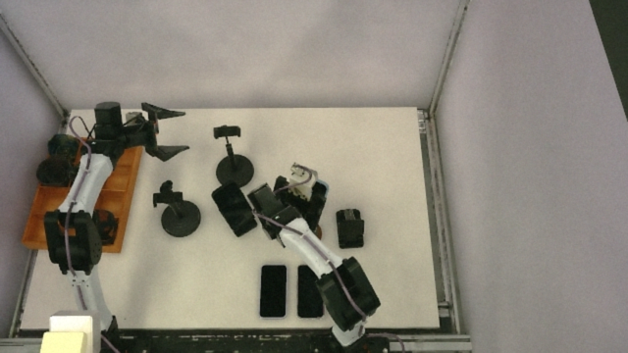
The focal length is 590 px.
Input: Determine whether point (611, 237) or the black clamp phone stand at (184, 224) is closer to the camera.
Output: point (611, 237)
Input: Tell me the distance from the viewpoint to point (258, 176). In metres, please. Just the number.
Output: 1.76
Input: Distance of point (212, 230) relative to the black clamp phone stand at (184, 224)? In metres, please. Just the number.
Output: 0.08
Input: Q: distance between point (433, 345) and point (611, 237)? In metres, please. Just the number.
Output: 0.82
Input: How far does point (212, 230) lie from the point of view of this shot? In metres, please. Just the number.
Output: 1.68
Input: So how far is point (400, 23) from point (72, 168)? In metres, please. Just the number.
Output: 1.03
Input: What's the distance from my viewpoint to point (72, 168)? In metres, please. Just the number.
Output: 1.73
